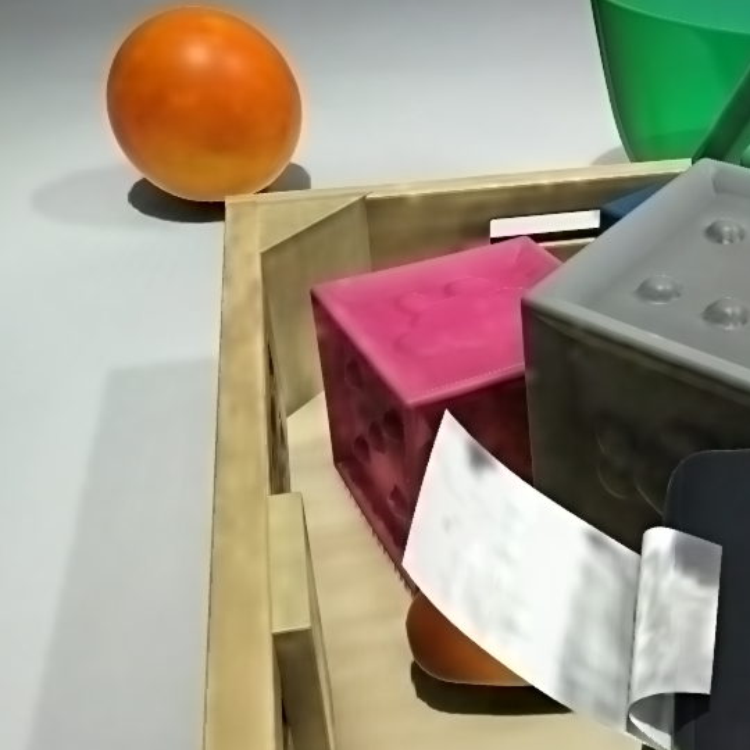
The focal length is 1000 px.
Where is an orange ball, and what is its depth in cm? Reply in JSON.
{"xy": [225, 110], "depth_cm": 35.4}
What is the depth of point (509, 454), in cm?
19.8
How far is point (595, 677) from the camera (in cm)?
8.8
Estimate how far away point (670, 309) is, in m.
0.15
